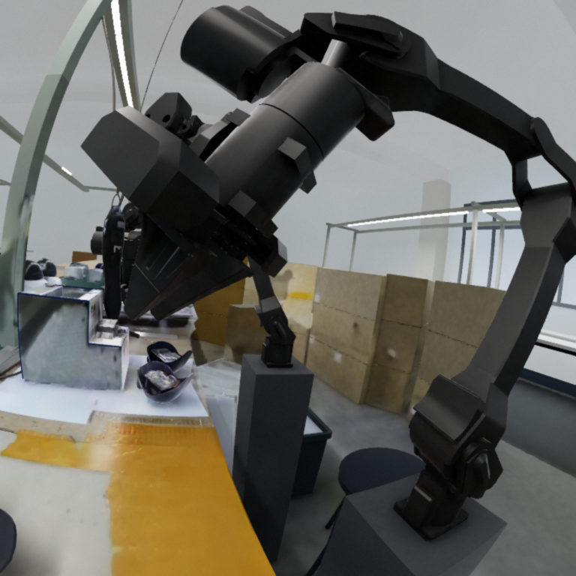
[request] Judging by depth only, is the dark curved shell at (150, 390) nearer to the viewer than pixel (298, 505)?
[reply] yes
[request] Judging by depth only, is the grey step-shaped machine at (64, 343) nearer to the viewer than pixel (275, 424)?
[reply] yes
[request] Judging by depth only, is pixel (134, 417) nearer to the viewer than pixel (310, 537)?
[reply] yes
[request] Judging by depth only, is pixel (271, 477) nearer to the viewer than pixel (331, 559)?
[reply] no
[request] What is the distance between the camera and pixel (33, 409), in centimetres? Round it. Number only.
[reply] 28
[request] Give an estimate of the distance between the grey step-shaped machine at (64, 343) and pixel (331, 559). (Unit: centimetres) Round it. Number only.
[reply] 49
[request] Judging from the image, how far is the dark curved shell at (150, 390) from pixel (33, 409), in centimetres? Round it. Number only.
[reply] 20
